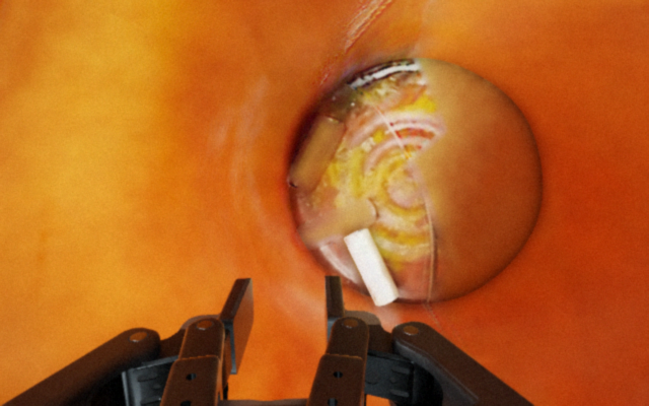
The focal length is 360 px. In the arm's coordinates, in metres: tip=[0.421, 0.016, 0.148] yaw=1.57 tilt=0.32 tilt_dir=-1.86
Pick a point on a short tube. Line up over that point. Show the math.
Short tube: at (374, 263)
Where the gripper would land: (355, 229)
Error right in the picture ≈ 0.020 m
Error up in the picture ≈ -0.022 m
Picture right, in the arm's axes = (cos(yaw), sin(yaw)) = (cos(1.57), sin(1.57)) = (0.001, 1.000)
Picture up, in the arm's axes = (-sin(yaw), cos(yaw)) = (-1.000, 0.001)
Move = error right × picture right + error up × picture up = 0.020 × (0.001, 1.000) + (-0.022) × (-1.000, 0.001) = (0.022, 0.020) m
Goal = tip + move = (0.421, 0.016) + (0.022, 0.020) = (0.443, 0.036) m
Length of the move = √(0.022² + 0.020²) = 0.030 m
Lined up already (within 0.02 m)? 0.030 ≥ 0.02, so no
